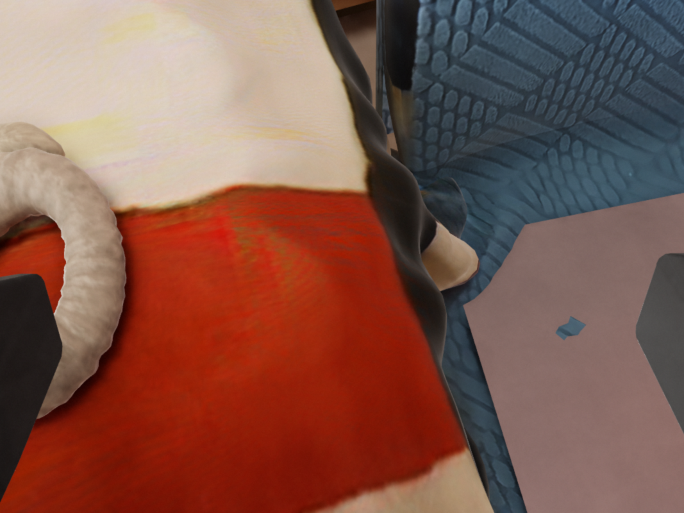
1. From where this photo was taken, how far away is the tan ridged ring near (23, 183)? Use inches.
around 4.9 in
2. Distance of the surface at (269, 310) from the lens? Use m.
around 0.131 m
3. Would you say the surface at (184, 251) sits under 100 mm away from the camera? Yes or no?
no
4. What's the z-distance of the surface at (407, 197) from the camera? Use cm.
around 19.3 cm
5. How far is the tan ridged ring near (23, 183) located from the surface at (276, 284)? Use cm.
around 6.9 cm
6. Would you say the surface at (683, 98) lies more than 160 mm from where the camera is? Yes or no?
yes
